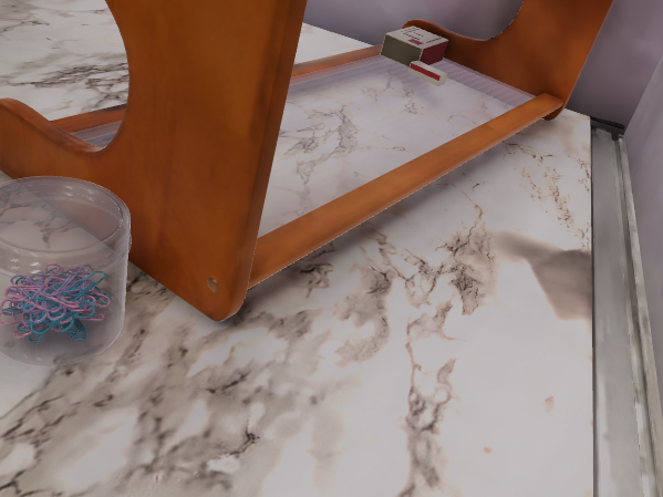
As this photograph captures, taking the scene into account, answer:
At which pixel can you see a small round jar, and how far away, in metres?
(33,304), 0.251 metres

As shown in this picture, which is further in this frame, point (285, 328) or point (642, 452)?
point (642, 452)

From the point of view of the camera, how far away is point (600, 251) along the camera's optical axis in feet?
1.657

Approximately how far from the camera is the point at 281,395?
288mm

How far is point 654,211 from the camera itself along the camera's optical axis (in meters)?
0.522

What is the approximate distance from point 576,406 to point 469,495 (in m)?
0.090

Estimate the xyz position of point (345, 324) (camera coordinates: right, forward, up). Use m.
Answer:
(0.007, 0.338, -0.039)

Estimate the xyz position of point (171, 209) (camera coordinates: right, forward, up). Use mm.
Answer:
(-73, 305, 17)

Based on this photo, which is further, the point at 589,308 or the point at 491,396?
the point at 589,308

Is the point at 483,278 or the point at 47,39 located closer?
the point at 483,278

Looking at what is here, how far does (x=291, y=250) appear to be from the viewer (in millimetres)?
337

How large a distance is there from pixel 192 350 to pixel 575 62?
0.501 meters

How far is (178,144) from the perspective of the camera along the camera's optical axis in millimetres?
287

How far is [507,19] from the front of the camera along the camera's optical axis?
74.3 cm

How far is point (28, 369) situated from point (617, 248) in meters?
0.425

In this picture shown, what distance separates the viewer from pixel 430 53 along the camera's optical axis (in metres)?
0.662

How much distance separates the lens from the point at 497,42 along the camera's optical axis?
2.218ft

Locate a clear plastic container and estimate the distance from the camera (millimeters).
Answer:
(30, 218), 256 millimeters

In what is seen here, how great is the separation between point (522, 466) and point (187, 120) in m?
0.205
